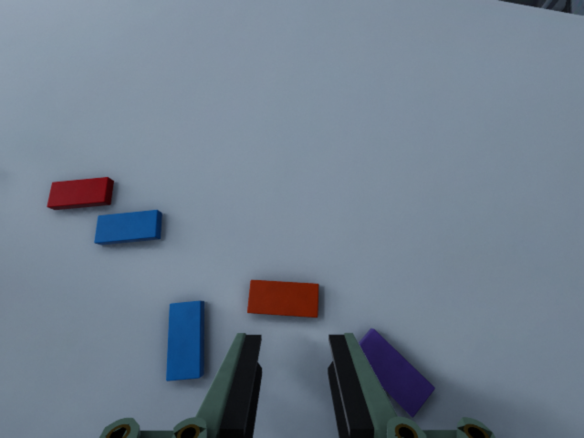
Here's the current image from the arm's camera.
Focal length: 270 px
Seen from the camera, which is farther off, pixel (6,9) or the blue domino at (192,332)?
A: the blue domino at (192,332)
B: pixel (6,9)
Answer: B
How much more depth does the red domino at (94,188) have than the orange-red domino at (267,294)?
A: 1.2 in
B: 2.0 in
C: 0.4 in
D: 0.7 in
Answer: A
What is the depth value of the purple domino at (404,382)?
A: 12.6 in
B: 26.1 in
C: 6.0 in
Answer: C
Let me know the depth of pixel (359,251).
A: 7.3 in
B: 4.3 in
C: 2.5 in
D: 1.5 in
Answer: A
